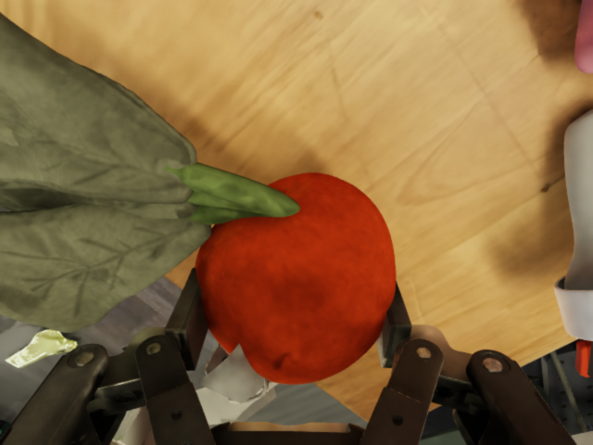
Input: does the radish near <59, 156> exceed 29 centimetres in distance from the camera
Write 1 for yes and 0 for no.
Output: 0
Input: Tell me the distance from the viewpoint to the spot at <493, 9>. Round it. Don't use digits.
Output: nineteen centimetres
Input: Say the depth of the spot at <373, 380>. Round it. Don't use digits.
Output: thirty-three centimetres
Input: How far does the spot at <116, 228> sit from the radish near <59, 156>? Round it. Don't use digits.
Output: three centimetres
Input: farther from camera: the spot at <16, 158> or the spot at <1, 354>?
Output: the spot at <1, 354>
